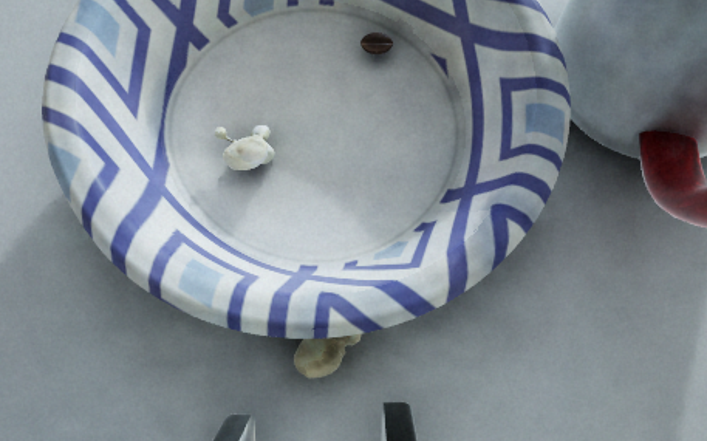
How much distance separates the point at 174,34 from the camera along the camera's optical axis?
0.556 feet

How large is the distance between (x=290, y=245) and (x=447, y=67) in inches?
3.39

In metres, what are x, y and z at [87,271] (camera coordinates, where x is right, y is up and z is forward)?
(-0.088, -0.017, 0.157)

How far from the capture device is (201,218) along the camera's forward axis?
158mm

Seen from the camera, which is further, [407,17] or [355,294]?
[407,17]

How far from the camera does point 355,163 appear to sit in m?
0.17

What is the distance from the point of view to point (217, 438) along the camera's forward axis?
4.06 inches

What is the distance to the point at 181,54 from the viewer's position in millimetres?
175

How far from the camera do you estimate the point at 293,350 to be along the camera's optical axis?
0.488ft

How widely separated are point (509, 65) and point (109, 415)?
162mm

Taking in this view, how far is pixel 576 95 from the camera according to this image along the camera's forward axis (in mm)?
161

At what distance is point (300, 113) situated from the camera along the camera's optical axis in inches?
6.80

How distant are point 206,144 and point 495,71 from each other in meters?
0.10

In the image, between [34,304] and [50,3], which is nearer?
[34,304]

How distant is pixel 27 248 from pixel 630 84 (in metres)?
0.20

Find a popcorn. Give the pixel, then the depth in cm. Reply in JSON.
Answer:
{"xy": [249, 150], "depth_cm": 15.4}

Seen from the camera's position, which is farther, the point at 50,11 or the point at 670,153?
the point at 50,11

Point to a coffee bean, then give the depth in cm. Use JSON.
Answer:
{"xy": [373, 39], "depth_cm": 17.5}

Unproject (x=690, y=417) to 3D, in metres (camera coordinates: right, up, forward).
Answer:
(0.101, -0.059, 0.142)
